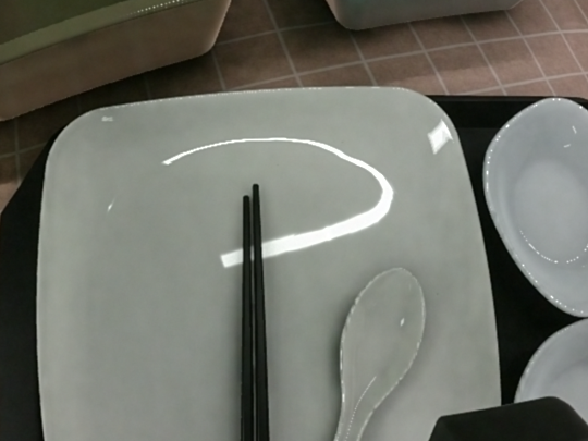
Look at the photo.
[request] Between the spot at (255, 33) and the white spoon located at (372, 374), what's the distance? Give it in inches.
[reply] 8.9 inches
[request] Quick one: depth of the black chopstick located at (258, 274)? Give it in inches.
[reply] 9.0 inches
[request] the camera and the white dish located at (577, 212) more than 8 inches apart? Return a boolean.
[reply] true
